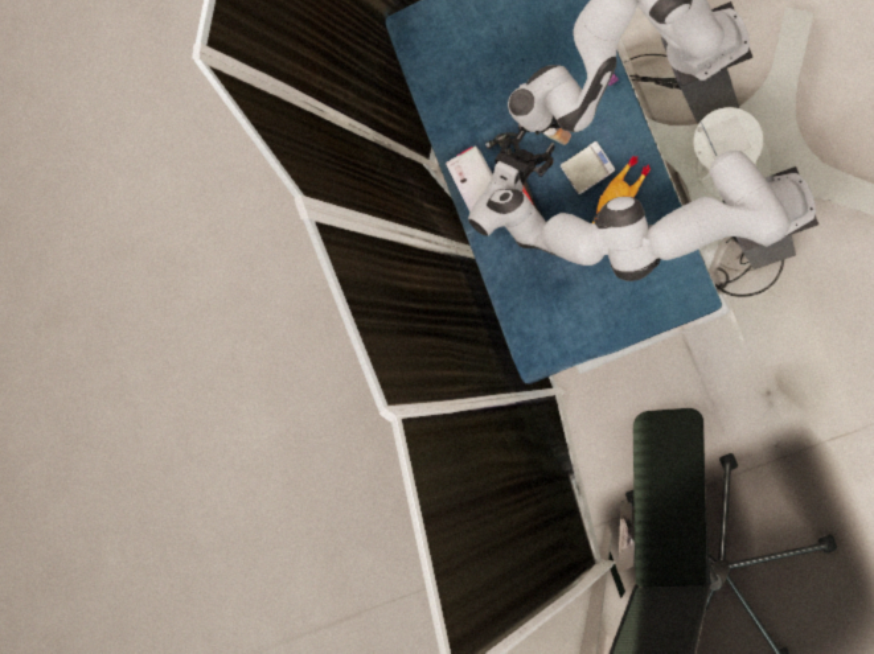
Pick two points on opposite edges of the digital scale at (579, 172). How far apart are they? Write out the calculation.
Real size: about 12.0 cm
Edges: (569, 179), (605, 156)
Apparent size = sqrt((605 - 569)^2 + (179 - 156)^2) = 43 px
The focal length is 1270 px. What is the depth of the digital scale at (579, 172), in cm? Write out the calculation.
Depth = focal length * real size / apparent size = 1270 * 12.0 / 43 = 354.4 cm
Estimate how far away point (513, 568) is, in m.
3.24
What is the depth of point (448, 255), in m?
3.78
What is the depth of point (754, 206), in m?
3.10
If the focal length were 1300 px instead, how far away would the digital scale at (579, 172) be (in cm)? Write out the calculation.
Depth = focal length * real size / apparent size = 1300 * 12.0 / 43 = 362.8 cm
